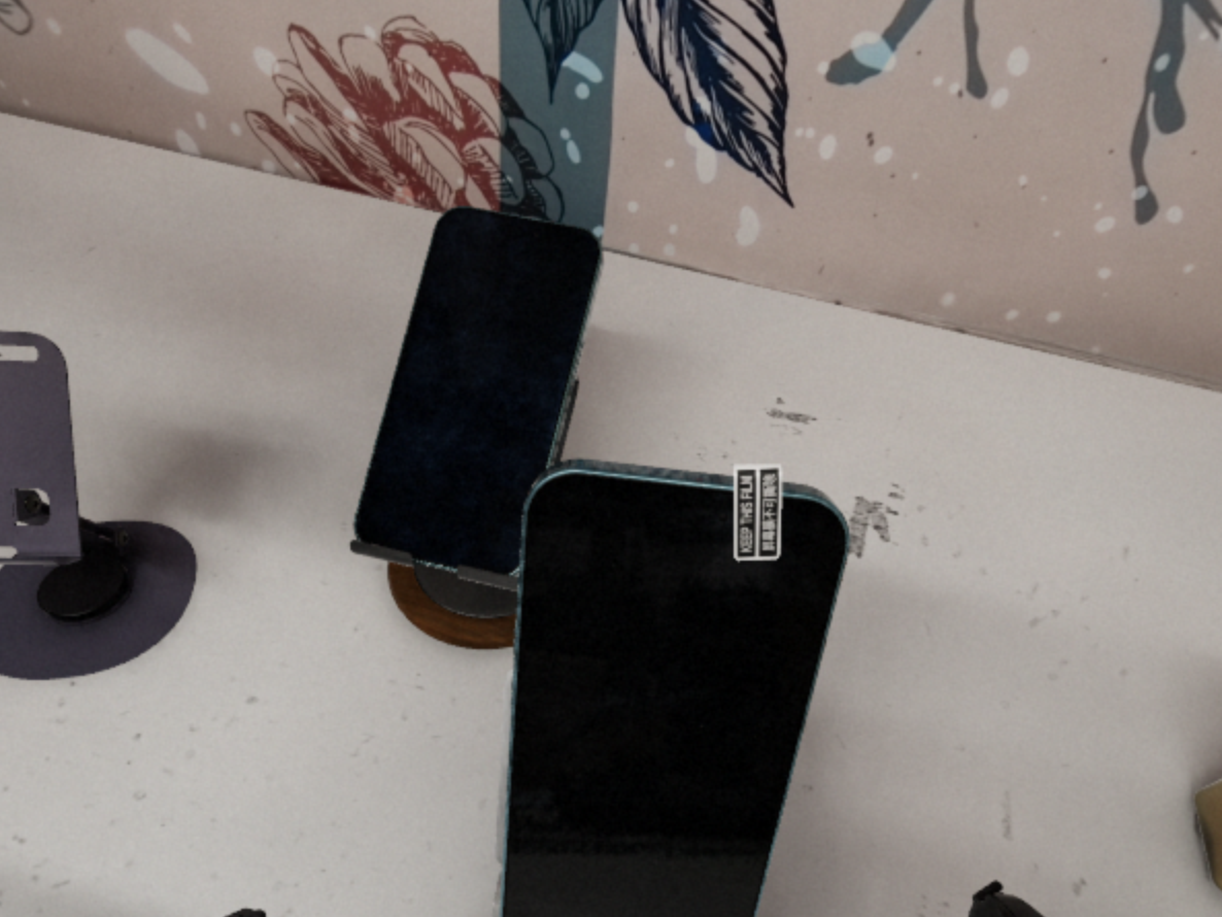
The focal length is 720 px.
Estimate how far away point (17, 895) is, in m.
0.243
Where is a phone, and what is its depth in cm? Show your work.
Pixel: (718, 652)
Endpoints: (511, 701), (805, 722)
Size in the image = √((805 - 511)² + (722 - 701)²) = 295 px
True size ≈ 7.1 cm
Distance from the camera = focal length × true size / size in the image = 720 × 7.1 / 295 = 17.3 cm
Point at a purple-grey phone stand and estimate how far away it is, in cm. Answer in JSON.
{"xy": [54, 580], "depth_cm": 31.0}
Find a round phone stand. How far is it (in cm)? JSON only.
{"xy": [489, 596], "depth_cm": 32.7}
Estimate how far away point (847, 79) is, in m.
0.473
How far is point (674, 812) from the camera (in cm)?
18.5
